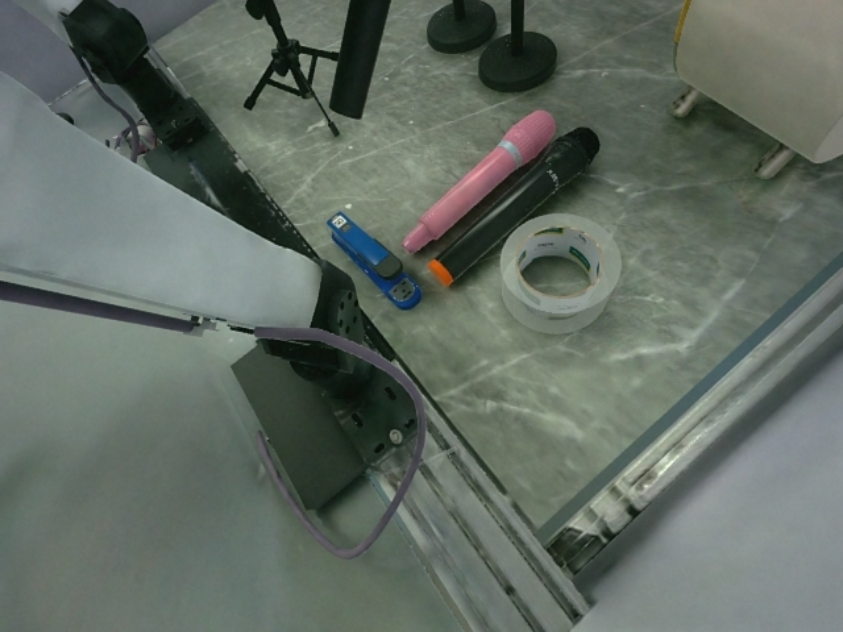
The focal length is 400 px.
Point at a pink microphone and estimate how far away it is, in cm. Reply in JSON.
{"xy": [499, 159], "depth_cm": 46.5}
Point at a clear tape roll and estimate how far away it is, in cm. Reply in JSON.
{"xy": [586, 307], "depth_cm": 35.7}
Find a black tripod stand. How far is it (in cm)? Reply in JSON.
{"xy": [285, 45], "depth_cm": 53.4}
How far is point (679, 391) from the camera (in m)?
0.363
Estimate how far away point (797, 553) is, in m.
0.191
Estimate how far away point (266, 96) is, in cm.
66.7
